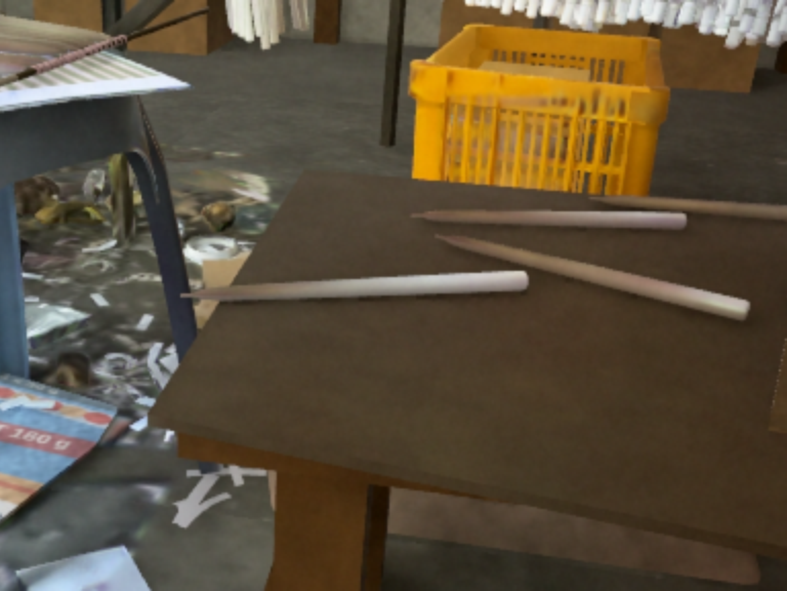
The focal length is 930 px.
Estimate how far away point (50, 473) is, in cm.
94.3
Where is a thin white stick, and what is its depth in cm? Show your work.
Location: (501, 280)
Endpoints: (180, 294), (528, 280)
Span in pixels = sqrt((528 - 180)**2 + (294 - 280)**2) = 348 px
Physical span ~ 20.6 cm
Depth = focal length * physical span / span in pixels = 930 * 20.6 / 348 = 55.1 cm
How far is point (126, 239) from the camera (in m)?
1.566
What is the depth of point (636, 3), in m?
1.021
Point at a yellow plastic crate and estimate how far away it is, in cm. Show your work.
Location: (624, 177)
Endpoints: (416, 99), (665, 119)
Span in pixels = sqrt((665 - 416)**2 + (119 - 99)**2) = 250 px
Physical span ~ 30.6 cm
Depth = focal length * physical span / span in pixels = 930 * 30.6 / 250 = 113.8 cm
